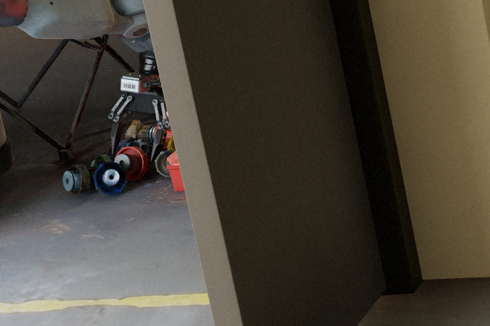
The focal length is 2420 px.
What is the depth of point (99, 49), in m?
4.07
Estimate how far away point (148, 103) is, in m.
4.36
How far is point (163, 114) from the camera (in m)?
4.34
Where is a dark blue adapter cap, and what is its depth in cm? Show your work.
Location: (113, 179)
Opposite edges: (95, 170), (124, 186)
Apparent size = √((124 − 95)² + (186 − 170)²) = 33 px
Actual size ≈ 5.9 cm
Depth = focal length × actual size / apparent size = 2420 × 5.9 / 33 = 432.7 cm
